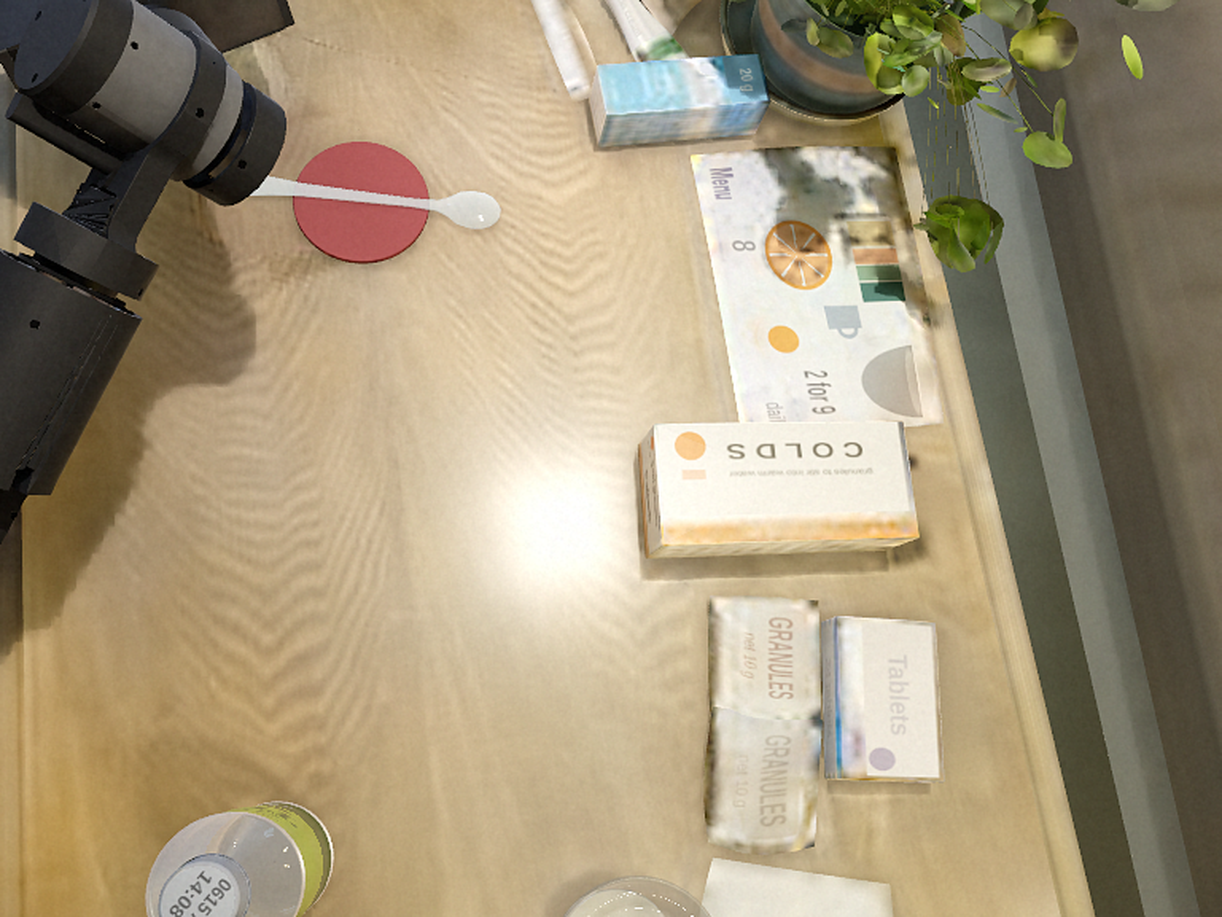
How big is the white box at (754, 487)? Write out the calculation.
Real span ~ 16.7 cm
Edges: (641, 491), (911, 482)
Span in the image = sqrt((911 - 641)**2 + (491 - 482)**2) = 270 px
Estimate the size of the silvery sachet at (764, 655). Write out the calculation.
Real span ~ 7.4 cm
Edges: (764, 597), (764, 717)
Span in the image = 717 - 597 = 120 px
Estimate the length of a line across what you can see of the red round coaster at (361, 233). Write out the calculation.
Real span ~ 7.6 cm
Edges: (299, 227), (418, 238)
Span in the image = sqrt((418 - 299)**2 + (238 - 227)**2) = 120 px
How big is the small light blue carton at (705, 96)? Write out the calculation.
Real span ~ 12.2 cm
Edges: (590, 106), (768, 92)
Span in the image = sqrt((768 - 590)**2 + (106 - 92)**2) = 179 px
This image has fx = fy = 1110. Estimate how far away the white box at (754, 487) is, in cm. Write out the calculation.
Depth = focal length * real span / span in the image = 1110 * 16.7 / 270 = 68.7 cm
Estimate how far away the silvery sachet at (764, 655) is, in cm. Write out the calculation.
Depth = focal length * real span / span in the image = 1110 * 7.4 / 120 = 68.5 cm
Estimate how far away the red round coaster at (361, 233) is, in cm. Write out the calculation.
Depth = focal length * real span / span in the image = 1110 * 7.6 / 120 = 70.3 cm
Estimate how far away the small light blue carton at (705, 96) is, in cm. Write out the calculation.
Depth = focal length * real span / span in the image = 1110 * 12.2 / 179 = 75.7 cm
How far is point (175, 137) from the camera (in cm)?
48.4
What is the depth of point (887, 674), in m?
0.68
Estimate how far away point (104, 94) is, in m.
0.46
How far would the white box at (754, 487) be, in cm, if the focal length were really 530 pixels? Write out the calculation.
Depth = focal length * real span / span in the image = 530 * 16.7 / 270 = 32.8 cm
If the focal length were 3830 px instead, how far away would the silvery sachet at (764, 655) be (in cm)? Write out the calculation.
Depth = focal length * real span / span in the image = 3830 * 7.4 / 120 = 236.2 cm
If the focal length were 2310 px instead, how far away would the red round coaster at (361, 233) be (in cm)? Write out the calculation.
Depth = focal length * real span / span in the image = 2310 * 7.6 / 120 = 146.3 cm
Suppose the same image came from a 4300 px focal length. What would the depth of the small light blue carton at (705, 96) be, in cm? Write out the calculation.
Depth = focal length * real span / span in the image = 4300 * 12.2 / 179 = 293.1 cm
